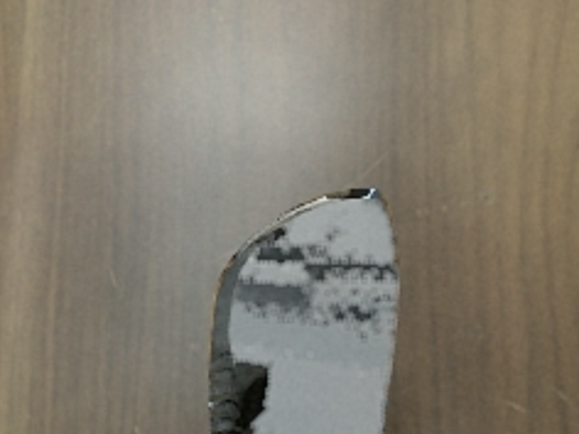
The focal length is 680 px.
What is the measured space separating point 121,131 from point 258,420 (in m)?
0.188

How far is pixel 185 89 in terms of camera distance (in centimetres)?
23.8

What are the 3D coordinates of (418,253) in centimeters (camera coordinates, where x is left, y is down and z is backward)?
(-4.4, 1.2, -23.3)

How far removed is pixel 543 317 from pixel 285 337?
195mm

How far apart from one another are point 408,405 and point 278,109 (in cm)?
10.9

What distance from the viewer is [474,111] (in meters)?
0.231

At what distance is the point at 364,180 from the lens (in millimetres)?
234

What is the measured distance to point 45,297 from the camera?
242 millimetres

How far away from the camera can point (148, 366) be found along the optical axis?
24.0 cm

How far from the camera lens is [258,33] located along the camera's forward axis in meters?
0.236

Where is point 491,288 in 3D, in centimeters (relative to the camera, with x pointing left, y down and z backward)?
(-6.9, 2.4, -23.2)

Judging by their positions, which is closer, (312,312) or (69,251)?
(312,312)

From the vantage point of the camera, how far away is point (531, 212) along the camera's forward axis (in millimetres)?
230

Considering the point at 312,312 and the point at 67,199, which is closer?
the point at 312,312

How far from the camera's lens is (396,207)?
0.234m

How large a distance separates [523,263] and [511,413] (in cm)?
5.0

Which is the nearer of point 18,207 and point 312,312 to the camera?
point 312,312
